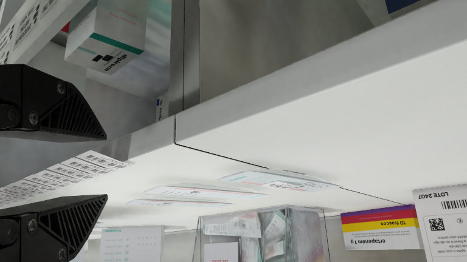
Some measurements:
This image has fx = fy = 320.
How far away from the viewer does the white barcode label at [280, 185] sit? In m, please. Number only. 0.271
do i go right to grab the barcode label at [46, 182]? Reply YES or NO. NO
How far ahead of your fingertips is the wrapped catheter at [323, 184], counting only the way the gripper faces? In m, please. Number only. 0.106
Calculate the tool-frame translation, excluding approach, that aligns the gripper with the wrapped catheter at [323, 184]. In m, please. right by 0.163, down by 0.017
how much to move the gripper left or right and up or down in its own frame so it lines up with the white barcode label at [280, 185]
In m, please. right by 0.123, down by 0.017
